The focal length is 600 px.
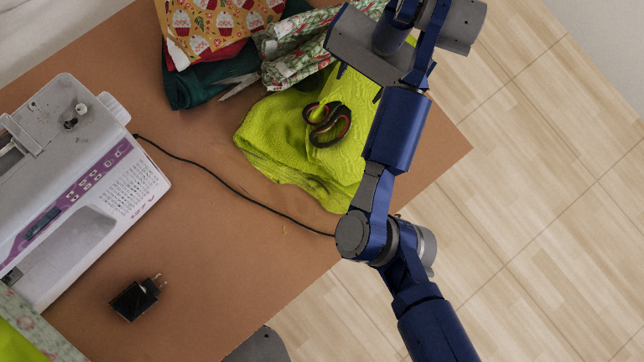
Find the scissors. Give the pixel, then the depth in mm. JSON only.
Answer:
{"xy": [244, 79], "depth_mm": 1104}

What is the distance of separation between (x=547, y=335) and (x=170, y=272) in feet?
4.465

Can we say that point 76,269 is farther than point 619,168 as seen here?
No

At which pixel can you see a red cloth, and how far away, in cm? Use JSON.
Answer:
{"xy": [236, 46], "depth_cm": 108.4}

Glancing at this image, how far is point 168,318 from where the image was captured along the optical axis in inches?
40.55

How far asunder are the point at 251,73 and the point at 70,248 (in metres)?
0.439

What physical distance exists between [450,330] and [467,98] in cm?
150.3

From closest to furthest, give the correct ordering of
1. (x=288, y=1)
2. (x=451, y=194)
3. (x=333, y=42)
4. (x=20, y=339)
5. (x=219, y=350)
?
1. (x=333, y=42)
2. (x=20, y=339)
3. (x=219, y=350)
4. (x=288, y=1)
5. (x=451, y=194)

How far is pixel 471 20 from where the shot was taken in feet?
2.224

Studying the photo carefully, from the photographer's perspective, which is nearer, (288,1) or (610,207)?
(288,1)

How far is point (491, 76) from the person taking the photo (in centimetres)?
204.4

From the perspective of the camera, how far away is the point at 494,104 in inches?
79.82

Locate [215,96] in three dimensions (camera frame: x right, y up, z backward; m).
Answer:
(-0.197, 0.156, -1.108)

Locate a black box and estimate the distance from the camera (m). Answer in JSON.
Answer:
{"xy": [134, 296], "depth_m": 0.998}

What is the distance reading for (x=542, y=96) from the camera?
2.058 meters

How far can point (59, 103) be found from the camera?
0.779 metres

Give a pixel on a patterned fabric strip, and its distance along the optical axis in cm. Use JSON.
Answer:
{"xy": [54, 345], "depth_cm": 92.9}

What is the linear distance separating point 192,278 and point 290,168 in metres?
0.262

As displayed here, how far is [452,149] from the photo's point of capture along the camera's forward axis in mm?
1156

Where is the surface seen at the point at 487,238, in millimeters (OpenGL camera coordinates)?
(539, -187, -1943)

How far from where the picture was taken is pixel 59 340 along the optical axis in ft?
3.055
